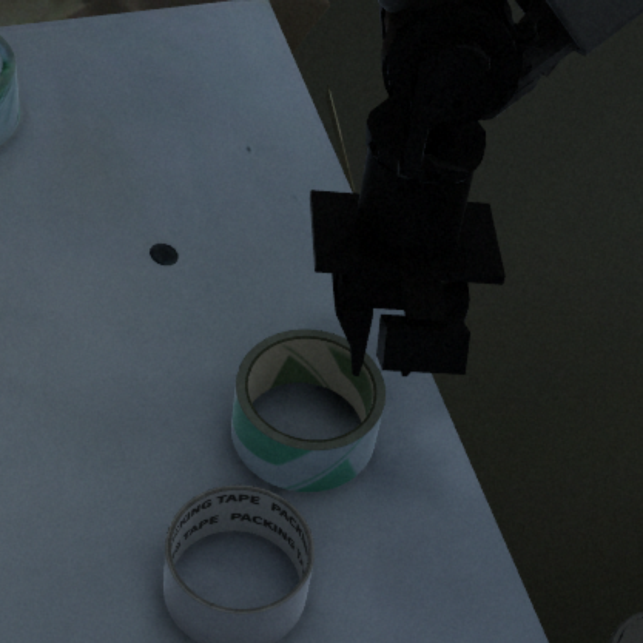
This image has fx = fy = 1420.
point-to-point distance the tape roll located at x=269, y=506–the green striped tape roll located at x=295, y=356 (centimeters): 11.8
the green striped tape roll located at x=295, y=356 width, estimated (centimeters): 8.9
